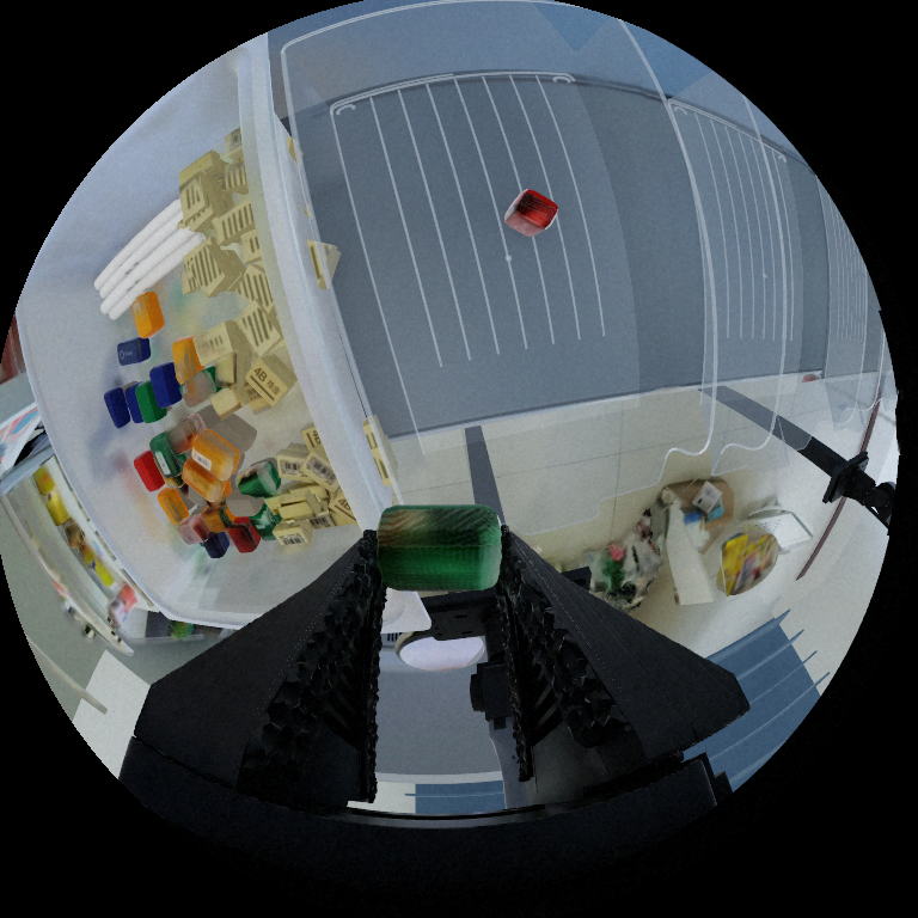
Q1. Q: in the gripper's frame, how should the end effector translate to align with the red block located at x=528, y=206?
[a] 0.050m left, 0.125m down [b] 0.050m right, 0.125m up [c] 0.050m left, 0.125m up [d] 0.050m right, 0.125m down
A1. [b] 0.050m right, 0.125m up

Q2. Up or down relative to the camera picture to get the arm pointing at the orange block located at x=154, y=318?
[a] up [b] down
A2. [a] up

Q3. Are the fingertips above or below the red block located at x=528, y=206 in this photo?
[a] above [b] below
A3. [b] below

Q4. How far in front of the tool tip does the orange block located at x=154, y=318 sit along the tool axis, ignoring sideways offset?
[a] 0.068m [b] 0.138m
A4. [b] 0.138m

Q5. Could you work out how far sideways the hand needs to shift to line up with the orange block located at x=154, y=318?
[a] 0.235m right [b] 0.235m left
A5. [b] 0.235m left

